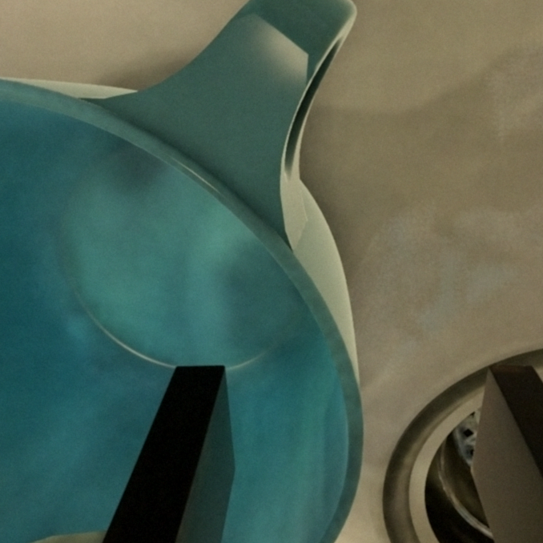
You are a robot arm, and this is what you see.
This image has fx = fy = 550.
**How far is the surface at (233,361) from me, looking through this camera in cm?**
15.0 centimeters

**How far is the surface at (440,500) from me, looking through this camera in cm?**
19.1 centimeters

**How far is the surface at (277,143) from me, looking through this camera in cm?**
6.2 centimeters

